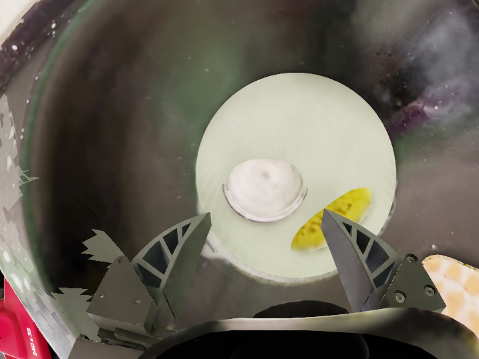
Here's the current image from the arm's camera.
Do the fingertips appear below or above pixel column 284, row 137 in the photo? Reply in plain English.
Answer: The fingertips appear below pixel column 284, row 137 in the photo.
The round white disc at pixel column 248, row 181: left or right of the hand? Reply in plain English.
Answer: From what I can see, left.
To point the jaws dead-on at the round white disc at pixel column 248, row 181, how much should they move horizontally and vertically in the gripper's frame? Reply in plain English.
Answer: Go 1.5 centimeters left and 3.8 centimeters down.
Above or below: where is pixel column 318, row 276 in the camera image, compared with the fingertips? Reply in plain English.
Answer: In the camera image, pixel column 318, row 276 is below the fingertips.
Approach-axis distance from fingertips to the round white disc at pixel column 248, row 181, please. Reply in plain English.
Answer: 12.2 centimeters in the pointing direction.
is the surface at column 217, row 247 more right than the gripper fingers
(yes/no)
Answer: no
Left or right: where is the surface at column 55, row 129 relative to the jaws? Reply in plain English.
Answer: My answer: left.
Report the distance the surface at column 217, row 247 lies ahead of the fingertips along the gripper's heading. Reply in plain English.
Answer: Approximately 9.0 centimeters.
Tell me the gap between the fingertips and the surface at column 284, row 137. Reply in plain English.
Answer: I estimate 15.3 centimeters.
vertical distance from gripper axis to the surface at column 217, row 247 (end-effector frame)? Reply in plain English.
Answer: You need 11.0 centimeters down.
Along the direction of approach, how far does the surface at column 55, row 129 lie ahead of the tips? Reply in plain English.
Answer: 3.1 centimeters more.
